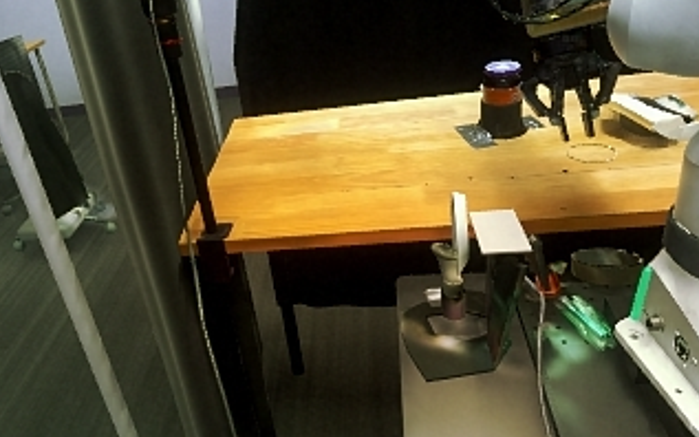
Q: How much distance separates the camera from the black jar holder located at <508, 129>?
A: 1.25 m
Q: Work out how far pixel <95, 367> is from the camera's viewpoint.
A: 0.89 m
Q: Which is closer: pixel <530, 389>, pixel <380, 73>?
A: pixel <530, 389>
Q: How far does the camera sit from pixel <214, 411>?
A: 1.21 m
Q: For the log: distance between the black jar holder located at <508, 129> and pixel <351, 219>?
A: 0.42 m
Q: How far into the scene is pixel <250, 38>, counting from the camera?
A: 1.66 m
Q: From where this photo was taken, how far away is pixel <351, 219>?
A: 1.03 m
Q: What's the camera's distance to pixel <543, 144>?
A: 1.21 m
